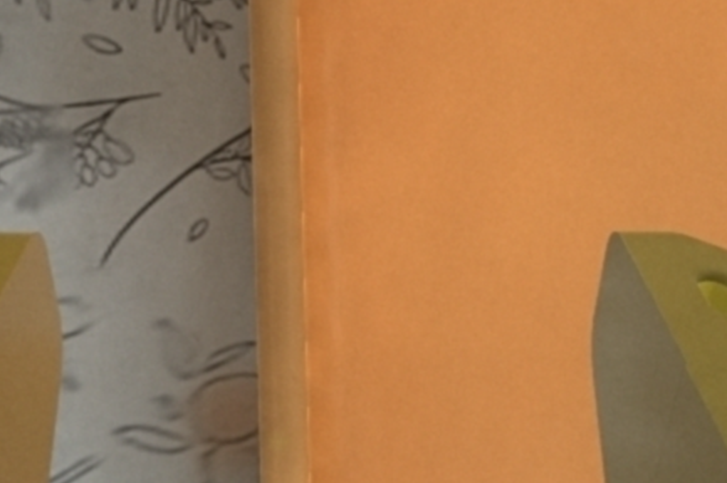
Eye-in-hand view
How far does the hand have to reach forward to get level with the spot at pixel (405, 54), in millimeters?
Answer:
112 millimetres
Sideways adjustment for the spot at pixel (405, 54), in millimeters?
Answer:
Right 12 millimetres
